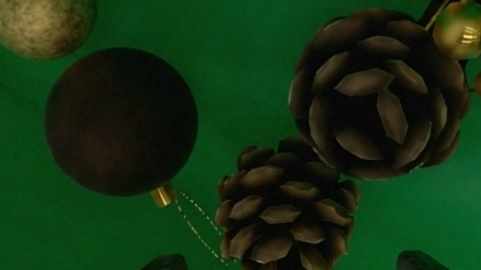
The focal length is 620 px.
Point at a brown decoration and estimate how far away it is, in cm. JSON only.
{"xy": [397, 69], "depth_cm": 11.6}
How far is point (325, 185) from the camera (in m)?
0.16
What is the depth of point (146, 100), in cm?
14.9
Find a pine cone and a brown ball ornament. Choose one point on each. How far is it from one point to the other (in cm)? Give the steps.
Pine cone: pixel (269, 214), depth ≈ 14.8 cm
Brown ball ornament: pixel (94, 131), depth ≈ 14.6 cm
Difference across the image ≈ 4.6 cm
Depth difference = 14.8 − 14.6 = 0.2 cm
Straight-line distance = √(difference across the image² + depth difference²) = √(4.6² + 0.2²) = 4.6 cm
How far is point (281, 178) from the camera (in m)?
0.15
